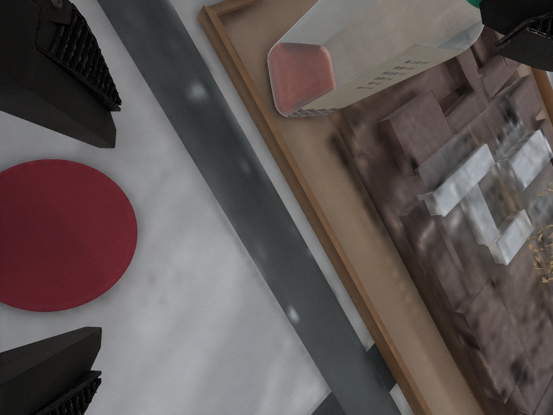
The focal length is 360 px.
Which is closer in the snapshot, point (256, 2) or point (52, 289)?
point (52, 289)

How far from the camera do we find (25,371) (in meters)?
0.11

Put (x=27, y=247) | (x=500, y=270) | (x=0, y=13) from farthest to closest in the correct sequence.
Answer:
(x=500, y=270) > (x=27, y=247) > (x=0, y=13)

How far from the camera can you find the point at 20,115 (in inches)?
5.11

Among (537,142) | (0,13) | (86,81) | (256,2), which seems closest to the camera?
(0,13)

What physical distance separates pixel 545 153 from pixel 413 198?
183 mm

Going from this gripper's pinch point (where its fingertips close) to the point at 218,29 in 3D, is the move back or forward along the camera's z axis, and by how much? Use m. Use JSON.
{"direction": "forward", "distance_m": 0.068}

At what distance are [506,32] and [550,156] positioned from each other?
30.9 centimetres

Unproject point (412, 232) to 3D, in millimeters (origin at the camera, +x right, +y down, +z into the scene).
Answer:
(119, 22, 318)

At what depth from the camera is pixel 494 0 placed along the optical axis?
0.501 ft

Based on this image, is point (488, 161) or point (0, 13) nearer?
point (0, 13)

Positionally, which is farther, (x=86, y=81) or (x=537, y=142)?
(x=537, y=142)

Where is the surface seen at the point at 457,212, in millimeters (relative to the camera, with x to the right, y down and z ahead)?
(167, 4, 335)

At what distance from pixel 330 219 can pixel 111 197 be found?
0.17 metres

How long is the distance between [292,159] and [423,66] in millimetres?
110

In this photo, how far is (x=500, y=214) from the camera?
1.210 ft

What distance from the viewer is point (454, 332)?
345mm

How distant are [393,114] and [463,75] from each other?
0.11m

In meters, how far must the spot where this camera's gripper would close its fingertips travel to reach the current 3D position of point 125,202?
0.05

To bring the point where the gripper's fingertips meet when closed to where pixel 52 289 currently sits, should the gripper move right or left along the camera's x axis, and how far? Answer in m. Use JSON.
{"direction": "left", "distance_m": 0.050}

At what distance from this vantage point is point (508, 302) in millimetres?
364

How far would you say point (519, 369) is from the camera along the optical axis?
0.36 metres

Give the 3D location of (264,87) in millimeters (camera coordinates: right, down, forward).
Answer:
(-9, -94, 285)

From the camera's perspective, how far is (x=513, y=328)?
0.36m

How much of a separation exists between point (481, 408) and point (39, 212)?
441mm

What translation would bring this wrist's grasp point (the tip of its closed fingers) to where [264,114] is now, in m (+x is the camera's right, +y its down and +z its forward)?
(0.071, -0.084, 0.081)

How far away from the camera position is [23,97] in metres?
0.11
